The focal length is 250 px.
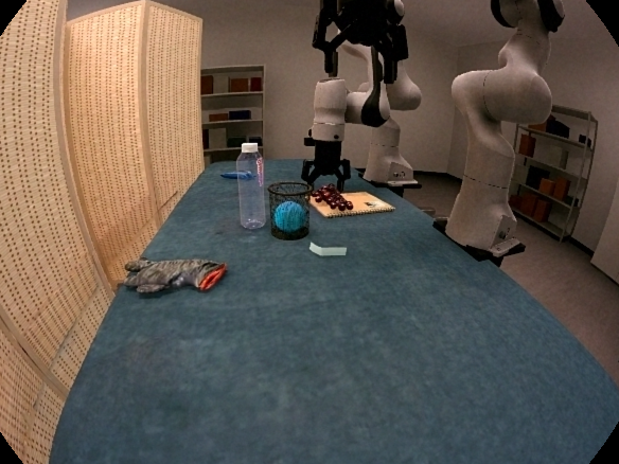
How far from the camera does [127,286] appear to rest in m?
0.310

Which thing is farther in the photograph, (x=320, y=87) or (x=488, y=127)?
(x=320, y=87)

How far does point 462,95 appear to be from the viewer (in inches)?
16.43

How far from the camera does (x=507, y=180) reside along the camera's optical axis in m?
0.396

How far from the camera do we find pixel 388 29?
0.278m

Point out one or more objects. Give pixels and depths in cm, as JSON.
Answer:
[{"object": "clear water bottle", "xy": [257, 213], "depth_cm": 51.2}, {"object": "mesh pen cup", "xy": [296, 235], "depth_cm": 48.5}]

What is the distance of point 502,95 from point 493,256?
0.330 meters

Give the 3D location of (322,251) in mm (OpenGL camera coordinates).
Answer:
(23, -34, -437)

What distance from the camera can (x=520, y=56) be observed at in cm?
29.1

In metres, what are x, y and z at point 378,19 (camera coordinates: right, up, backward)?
(0.104, 0.315, -0.268)

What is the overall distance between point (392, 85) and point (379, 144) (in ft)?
0.733

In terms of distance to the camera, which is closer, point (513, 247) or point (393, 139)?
point (513, 247)

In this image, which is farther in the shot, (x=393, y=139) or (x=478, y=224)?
(x=393, y=139)

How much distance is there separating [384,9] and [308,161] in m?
0.453

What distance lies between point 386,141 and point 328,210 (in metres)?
0.415

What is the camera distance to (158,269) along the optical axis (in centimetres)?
33.0

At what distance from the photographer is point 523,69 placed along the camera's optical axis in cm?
27.5

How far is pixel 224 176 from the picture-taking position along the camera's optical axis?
921 millimetres
